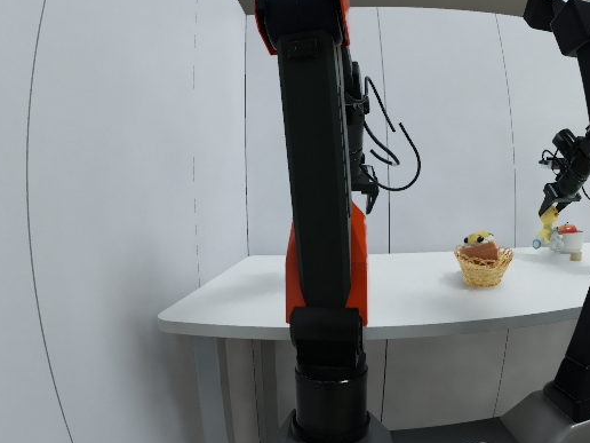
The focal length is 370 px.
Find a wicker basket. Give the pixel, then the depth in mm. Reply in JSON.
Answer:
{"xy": [488, 275], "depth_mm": 552}

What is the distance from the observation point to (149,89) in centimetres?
46.5

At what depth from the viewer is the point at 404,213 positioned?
100.5 cm

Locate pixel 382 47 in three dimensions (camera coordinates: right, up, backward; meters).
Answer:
(0.260, 0.513, -0.980)

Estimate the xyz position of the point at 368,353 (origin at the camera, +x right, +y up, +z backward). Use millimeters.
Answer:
(221, -397, -1040)

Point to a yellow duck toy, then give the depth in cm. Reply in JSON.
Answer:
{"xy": [552, 242], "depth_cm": 75.2}

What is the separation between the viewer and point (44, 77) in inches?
10.15

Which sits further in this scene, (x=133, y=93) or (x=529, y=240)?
(x=529, y=240)

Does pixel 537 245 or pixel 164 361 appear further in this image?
pixel 537 245

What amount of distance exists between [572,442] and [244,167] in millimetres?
970

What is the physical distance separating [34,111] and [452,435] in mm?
571

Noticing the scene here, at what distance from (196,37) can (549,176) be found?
1.06m

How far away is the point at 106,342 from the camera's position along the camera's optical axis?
0.36 metres

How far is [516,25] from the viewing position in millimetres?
918

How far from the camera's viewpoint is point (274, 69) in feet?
3.36

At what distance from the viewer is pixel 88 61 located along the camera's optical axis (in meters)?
0.32

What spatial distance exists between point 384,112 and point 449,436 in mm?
465

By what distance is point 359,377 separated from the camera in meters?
0.35

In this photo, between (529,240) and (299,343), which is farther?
(529,240)
